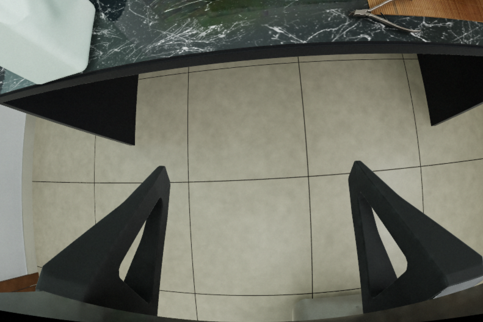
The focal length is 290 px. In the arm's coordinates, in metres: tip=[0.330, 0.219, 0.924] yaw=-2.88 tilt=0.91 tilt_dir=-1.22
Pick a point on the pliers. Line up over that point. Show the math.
Pliers: pixel (392, 25)
Going straight down, the gripper lands at: (281, 184)
Offset right in the picture: about 0.156 m
Offset up in the picture: about 0.183 m
Picture right, in the arm's axes = (cos(yaw), sin(yaw)) = (cos(-2.88), sin(-2.88)) = (-0.966, -0.259)
Picture up, in the arm's axes = (-sin(yaw), cos(yaw)) = (0.259, -0.966)
Move = offset right * picture right + offset up * picture up = 0.156 * (-0.966, -0.259) + 0.183 * (0.259, -0.966) = (-0.103, -0.217) m
Goal = tip + move = (0.330, 0.219) + (-0.103, -0.217) = (0.227, 0.002) m
Length of the move = sqrt((-0.103)^2 + (-0.217)^2) = 0.240 m
Lined up to begin with (within 0.02 m)? 0.240 >= 0.02, so no
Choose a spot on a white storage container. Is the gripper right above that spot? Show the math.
White storage container: pixel (37, 41)
Going straight down, the gripper lands at: (281, 184)
Offset right in the picture: about -0.261 m
Offset up in the picture: about 0.146 m
Picture right, in the arm's axes = (cos(yaw), sin(yaw)) = (cos(-2.88), sin(-2.88)) = (-0.966, -0.259)
Picture up, in the arm's axes = (-sin(yaw), cos(yaw)) = (0.259, -0.966)
Move = offset right * picture right + offset up * picture up = -0.261 * (-0.966, -0.259) + 0.146 * (0.259, -0.966) = (0.290, -0.073) m
Goal = tip + move = (0.330, 0.219) + (0.290, -0.073) = (0.620, 0.146) m
Length of the move = sqrt(0.290^2 + (-0.073)^2) = 0.299 m
Lined up (within 0.02 m)? 0.299 >= 0.02, so no
